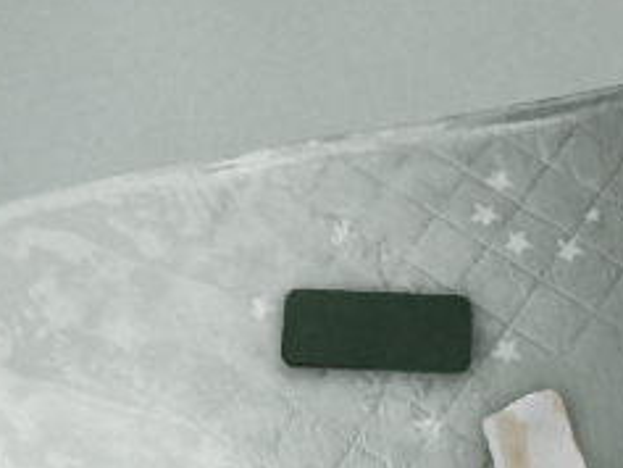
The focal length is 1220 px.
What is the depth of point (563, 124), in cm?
111.2
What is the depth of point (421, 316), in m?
1.02
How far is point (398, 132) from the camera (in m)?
1.10
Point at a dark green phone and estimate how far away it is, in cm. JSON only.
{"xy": [398, 340], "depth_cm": 101.7}
